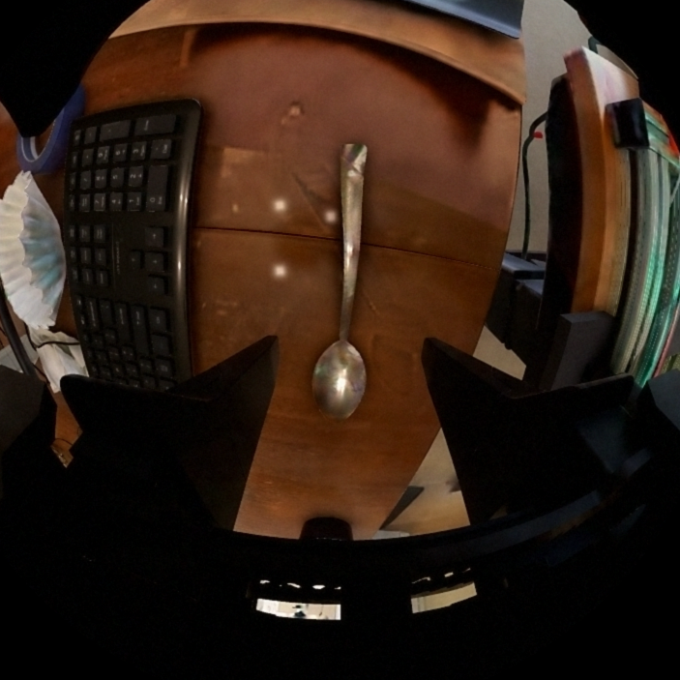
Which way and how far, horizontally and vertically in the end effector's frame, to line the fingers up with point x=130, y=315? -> 18.0 centimetres left; 2.4 centimetres down
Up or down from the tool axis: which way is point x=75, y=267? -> up
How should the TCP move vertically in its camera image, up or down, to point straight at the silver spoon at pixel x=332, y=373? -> down
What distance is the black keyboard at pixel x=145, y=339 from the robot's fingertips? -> 19.0 centimetres
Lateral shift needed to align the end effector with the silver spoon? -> 0.7 centimetres left
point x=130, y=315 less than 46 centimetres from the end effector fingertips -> yes
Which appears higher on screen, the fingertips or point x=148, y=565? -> the fingertips
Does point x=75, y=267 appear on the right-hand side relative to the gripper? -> no
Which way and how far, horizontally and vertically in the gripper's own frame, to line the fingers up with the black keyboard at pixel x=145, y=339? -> 16.7 centimetres left; 4.4 centimetres down
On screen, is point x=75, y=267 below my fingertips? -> no
